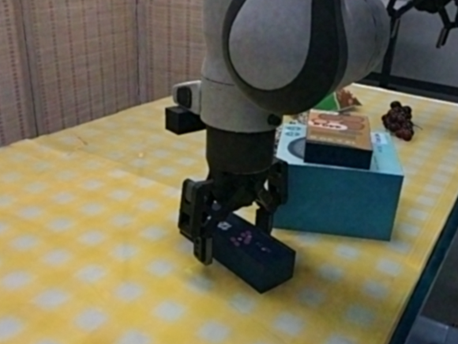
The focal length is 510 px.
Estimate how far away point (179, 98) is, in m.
0.561
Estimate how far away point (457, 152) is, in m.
1.012
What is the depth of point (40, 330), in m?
0.482
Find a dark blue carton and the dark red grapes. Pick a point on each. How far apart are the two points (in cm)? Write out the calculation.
Dark blue carton: pixel (247, 251), depth ~ 56.2 cm
Dark red grapes: pixel (394, 116), depth ~ 106.6 cm
Difference across the image ~ 37.5 cm
Depth difference = 106.6 - 56.2 = 50.4 cm
Distance = sqrt(difference across the image**2 + depth difference**2) = sqrt(37.5**2 + 50.4**2) = 62.8 cm
